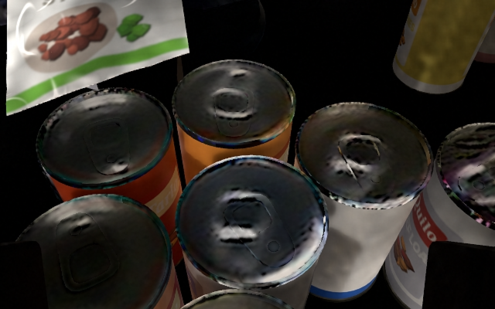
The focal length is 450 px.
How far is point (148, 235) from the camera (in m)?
0.153
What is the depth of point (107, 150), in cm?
17.6
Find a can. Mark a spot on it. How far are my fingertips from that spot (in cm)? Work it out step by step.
Where the fingertips would meet: at (235, 280), depth: about 7.1 cm
Can: at (241, 239), depth: about 15.2 cm
Forward = object depth - fingertip depth = 15.2 - 7.1 = 8.1 cm
Right of the fingertips: about 0.0 cm
Down from the fingertips: about 0.9 cm
Distance = sqrt(forward^2 + right^2 + down^2) = sqrt(8.1^2 + 0.0^2 + 0.9^2) = 8.1 cm
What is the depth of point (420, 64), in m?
0.310
